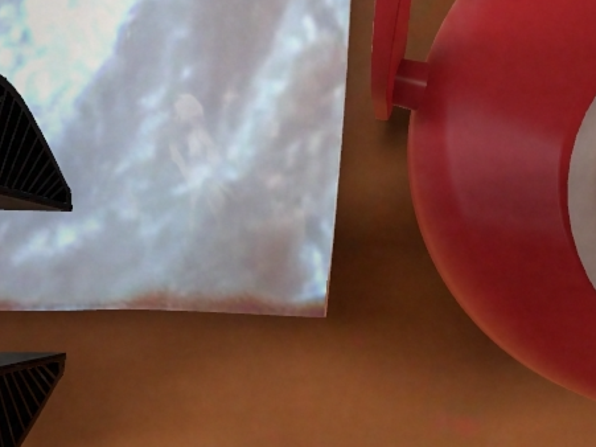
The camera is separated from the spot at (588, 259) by 5.1 in.
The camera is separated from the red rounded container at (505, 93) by 5.8 in.
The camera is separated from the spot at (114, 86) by 8.0 in.
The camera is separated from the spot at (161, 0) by 8.1 in.
